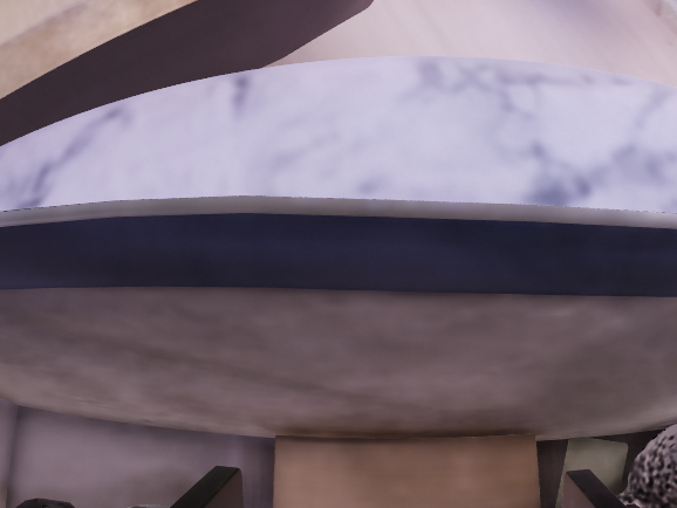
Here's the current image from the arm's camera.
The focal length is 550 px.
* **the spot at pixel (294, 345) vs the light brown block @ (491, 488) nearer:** spot at pixel (294, 345)
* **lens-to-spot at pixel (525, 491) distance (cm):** 14.1
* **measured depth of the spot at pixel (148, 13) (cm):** 22.6
